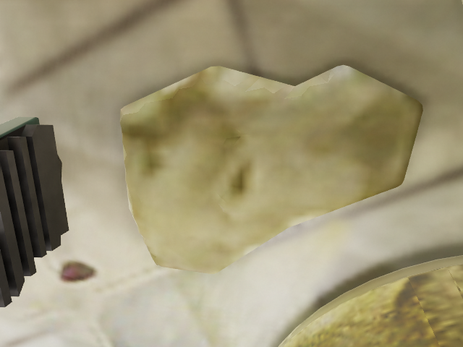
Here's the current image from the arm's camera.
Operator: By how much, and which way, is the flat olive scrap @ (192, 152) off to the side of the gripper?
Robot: 15 millimetres left
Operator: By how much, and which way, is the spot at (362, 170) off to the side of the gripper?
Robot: 24 millimetres right
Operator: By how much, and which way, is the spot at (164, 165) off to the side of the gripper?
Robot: 22 millimetres left
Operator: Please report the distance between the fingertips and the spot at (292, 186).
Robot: Approx. 20 millimetres
